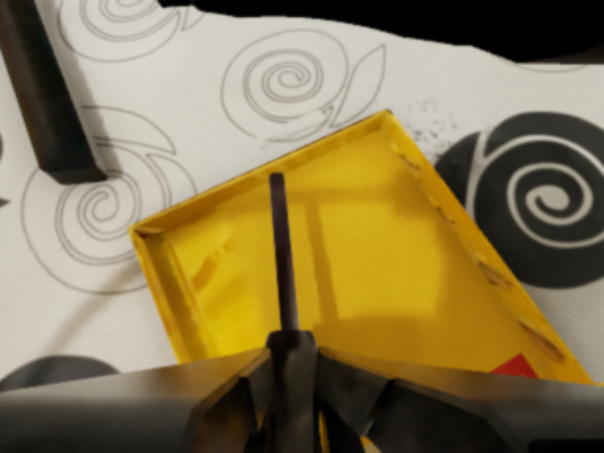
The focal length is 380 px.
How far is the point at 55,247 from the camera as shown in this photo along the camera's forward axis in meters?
0.13

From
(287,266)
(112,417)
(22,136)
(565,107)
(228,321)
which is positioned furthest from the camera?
(565,107)

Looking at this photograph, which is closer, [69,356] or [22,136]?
[69,356]

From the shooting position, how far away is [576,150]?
160mm

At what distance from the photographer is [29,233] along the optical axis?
13.3 centimetres

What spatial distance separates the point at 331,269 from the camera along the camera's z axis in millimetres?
134

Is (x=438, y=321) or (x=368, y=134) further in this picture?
(x=368, y=134)

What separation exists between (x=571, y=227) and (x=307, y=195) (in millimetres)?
98

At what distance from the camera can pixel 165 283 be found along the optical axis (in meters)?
0.13

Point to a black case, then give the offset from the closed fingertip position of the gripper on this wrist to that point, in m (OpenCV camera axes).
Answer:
[52, 136], offset (-0.090, -0.071, 0.037)

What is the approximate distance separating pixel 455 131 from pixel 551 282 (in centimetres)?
6.6

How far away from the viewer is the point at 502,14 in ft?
0.05

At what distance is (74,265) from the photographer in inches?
5.15

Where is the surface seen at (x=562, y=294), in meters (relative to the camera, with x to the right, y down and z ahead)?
(0.089, 0.024, 0.139)

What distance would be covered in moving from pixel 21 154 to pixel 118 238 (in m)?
0.06

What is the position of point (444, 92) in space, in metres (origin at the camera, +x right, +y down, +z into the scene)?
(0.059, -0.057, 0.166)

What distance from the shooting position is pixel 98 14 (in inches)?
6.69

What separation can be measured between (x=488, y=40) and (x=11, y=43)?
0.20 meters
